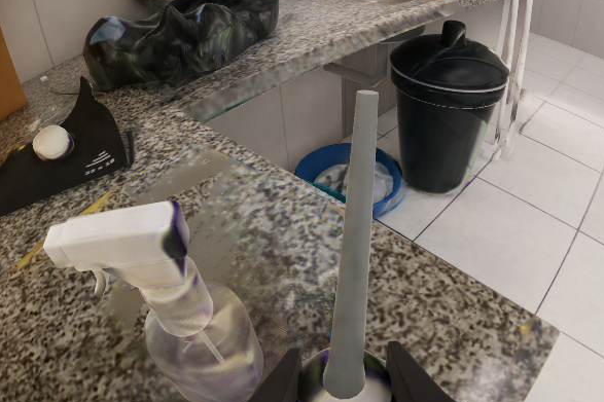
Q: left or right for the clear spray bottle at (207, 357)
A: left
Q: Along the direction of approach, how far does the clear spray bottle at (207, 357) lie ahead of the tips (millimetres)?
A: 59 millimetres
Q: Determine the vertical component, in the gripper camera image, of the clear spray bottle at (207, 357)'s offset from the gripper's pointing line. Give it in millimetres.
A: down: 59 millimetres
